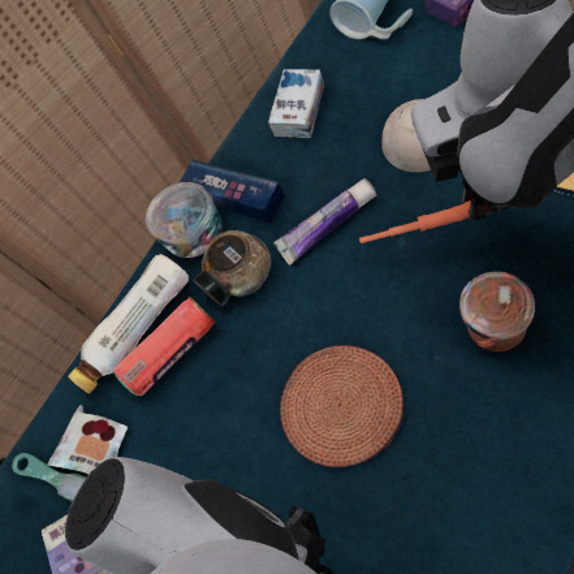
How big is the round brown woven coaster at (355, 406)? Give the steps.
Real size ≈ 16.0 cm
Edges: (298, 450), (385, 363)
Apparent size = sqrt((385 - 298)^2 + (450 - 363)^2) = 123 px
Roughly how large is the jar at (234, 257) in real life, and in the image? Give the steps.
Real size ≈ 9.8 cm
Edges: (212, 239), (264, 282)
Apparent size = sqrt((264 - 212)^2 + (282 - 239)^2) = 67 px
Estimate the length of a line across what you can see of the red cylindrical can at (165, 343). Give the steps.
Real size ≈ 15.0 cm
Edges: (123, 386), (202, 308)
Apparent size = sqrt((202 - 123)^2 + (386 - 308)^2) = 111 px
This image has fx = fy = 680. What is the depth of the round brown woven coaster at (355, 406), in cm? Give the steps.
Depth = focal length * real size / apparent size = 680 * 16.0 / 123 = 88.5 cm
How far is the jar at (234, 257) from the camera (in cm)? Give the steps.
Depth = focal length * real size / apparent size = 680 * 9.8 / 67 = 99.5 cm
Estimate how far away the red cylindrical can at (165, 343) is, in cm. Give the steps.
Depth = focal length * real size / apparent size = 680 * 15.0 / 111 = 91.9 cm
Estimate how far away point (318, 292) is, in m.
0.98
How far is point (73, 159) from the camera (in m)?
1.57
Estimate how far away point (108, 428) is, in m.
0.94
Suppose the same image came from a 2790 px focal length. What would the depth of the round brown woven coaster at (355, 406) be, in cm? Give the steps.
Depth = focal length * real size / apparent size = 2790 * 16.0 / 123 = 362.9 cm
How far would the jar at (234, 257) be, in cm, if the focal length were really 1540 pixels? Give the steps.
Depth = focal length * real size / apparent size = 1540 * 9.8 / 67 = 225.3 cm
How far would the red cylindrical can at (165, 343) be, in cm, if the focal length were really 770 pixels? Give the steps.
Depth = focal length * real size / apparent size = 770 * 15.0 / 111 = 104.1 cm
